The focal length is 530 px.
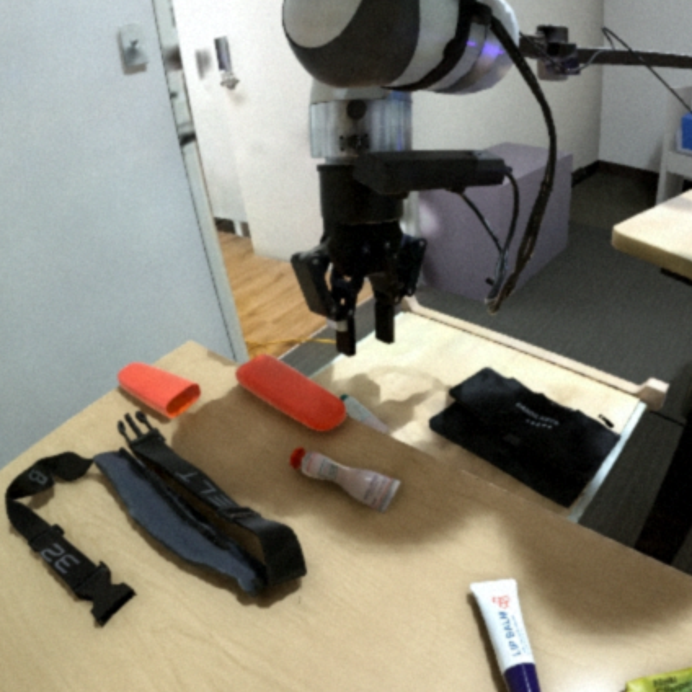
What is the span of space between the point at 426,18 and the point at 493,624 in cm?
34.8

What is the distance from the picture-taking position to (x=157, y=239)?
130.4 centimetres

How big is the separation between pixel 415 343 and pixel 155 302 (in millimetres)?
932

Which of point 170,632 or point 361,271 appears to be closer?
point 170,632

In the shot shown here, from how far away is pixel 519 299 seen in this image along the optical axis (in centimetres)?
212.0

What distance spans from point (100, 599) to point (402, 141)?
0.409m

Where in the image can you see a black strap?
(131, 482)

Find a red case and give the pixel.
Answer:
[271, 381]

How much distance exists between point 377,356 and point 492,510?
0.322 metres

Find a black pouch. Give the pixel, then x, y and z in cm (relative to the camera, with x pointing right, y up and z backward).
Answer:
(539,423), at (18.5, -7.2, -47.5)

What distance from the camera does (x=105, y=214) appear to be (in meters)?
1.170

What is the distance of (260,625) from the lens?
11.13 inches

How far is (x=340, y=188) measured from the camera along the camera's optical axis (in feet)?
1.386

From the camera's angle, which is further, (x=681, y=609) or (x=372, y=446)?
(x=372, y=446)

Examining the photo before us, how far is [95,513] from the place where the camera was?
14.77 inches

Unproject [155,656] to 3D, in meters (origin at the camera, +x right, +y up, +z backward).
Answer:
(-0.120, -0.186, -0.268)

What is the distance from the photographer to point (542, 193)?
0.336 m

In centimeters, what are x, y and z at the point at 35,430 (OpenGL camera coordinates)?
(-78.9, -18.9, -116.1)

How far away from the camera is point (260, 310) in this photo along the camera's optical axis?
228.1cm

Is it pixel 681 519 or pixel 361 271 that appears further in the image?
pixel 681 519
